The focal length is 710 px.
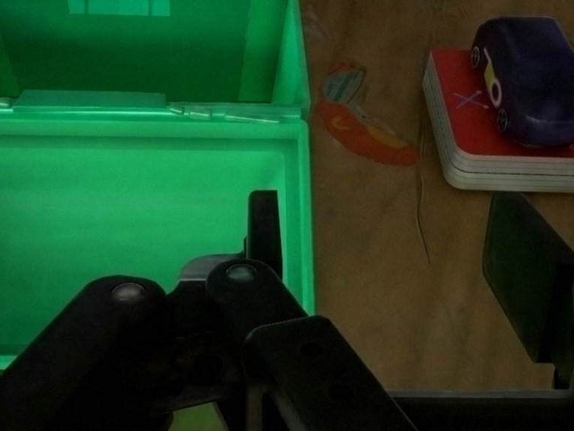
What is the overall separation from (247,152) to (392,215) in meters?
0.077

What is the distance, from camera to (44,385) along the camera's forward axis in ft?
0.298

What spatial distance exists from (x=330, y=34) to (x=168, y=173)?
0.514ft

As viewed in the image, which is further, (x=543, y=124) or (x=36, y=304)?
(x=543, y=124)

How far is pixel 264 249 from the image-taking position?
0.132 metres

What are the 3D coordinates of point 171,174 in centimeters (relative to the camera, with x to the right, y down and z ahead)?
(-4.0, -1.4, 24.7)

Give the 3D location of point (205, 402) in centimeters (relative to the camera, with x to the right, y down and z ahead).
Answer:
(-1.4, 3.2, 12.0)

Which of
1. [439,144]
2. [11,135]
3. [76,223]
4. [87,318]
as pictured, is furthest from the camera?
[439,144]

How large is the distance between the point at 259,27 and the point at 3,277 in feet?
0.462

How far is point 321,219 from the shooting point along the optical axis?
28.1 cm

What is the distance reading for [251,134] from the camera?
0.764 feet

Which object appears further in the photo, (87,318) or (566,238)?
(566,238)

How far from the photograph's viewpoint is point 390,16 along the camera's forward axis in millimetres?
380

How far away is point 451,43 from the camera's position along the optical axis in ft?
1.205

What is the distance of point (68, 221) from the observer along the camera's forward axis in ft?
0.823

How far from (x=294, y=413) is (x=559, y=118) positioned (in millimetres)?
225

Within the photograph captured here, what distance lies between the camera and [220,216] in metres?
0.256
